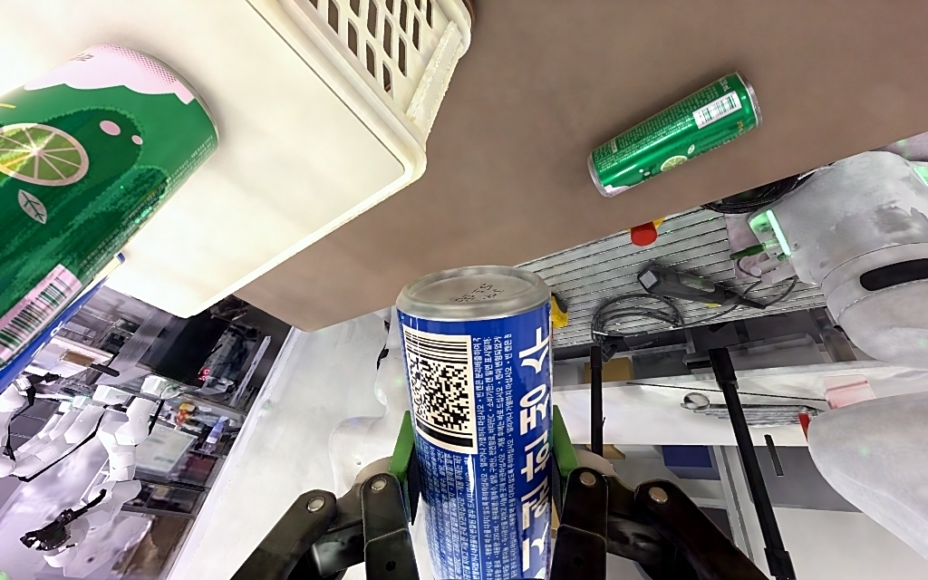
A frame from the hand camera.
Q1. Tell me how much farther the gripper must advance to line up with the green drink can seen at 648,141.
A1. about 207 mm

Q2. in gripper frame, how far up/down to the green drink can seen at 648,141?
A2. 147 mm up

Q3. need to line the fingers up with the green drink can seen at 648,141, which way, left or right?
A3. right

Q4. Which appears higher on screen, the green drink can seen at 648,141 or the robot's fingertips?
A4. the green drink can seen at 648,141

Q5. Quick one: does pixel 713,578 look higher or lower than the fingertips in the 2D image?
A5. lower

